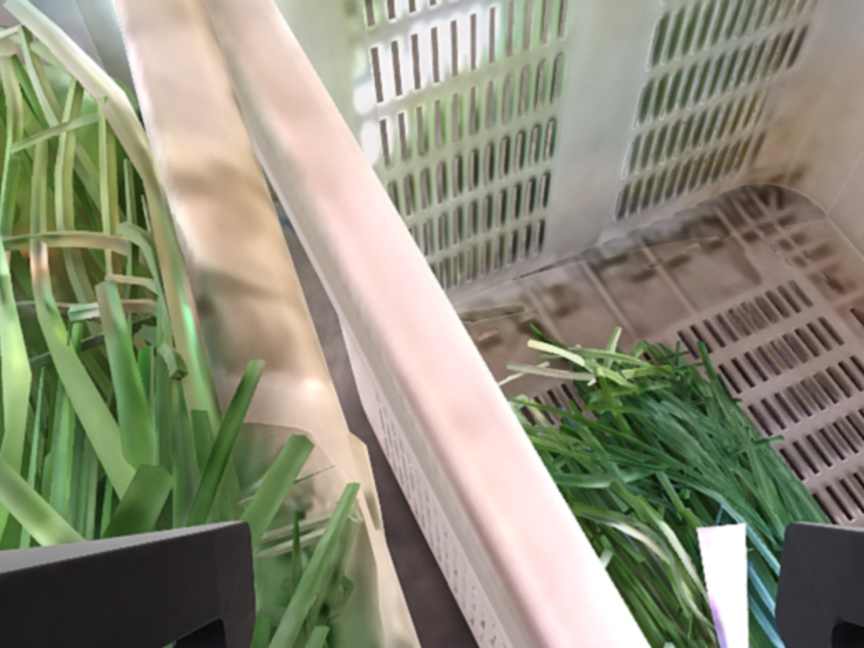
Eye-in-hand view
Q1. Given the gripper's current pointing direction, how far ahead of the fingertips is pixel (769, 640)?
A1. about 0.323 m

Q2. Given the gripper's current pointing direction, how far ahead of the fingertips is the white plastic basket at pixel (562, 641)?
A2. about 0.062 m

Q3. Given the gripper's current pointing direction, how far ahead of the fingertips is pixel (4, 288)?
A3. about 0.137 m

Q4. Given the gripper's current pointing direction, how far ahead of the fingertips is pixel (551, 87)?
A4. about 0.428 m

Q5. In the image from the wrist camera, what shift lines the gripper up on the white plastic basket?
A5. 0.017 m to the right and 0.050 m down

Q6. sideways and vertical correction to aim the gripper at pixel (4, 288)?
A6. 0.134 m to the left and 0.016 m up

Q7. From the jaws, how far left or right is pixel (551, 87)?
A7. 0.058 m to the right

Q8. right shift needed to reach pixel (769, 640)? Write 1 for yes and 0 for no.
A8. 1

